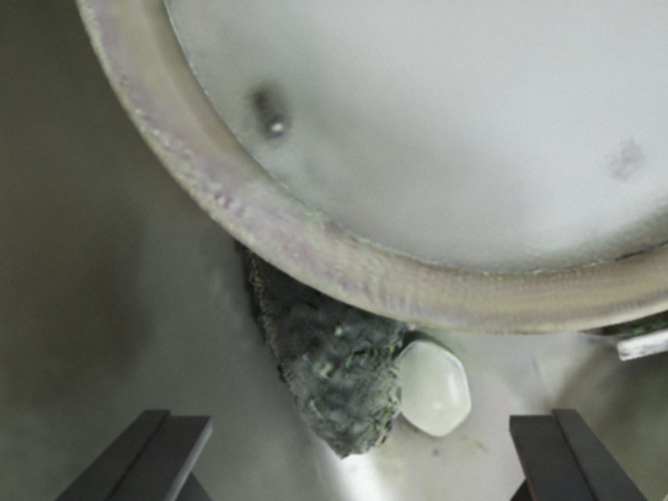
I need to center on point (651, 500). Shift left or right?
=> right
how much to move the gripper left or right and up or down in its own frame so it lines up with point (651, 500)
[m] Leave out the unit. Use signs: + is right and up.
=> (0.082, -0.050)
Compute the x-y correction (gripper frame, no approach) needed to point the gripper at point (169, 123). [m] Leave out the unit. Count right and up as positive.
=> (-0.039, 0.060)
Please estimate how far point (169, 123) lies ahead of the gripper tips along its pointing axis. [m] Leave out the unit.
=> 0.025
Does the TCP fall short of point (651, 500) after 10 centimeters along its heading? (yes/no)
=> No
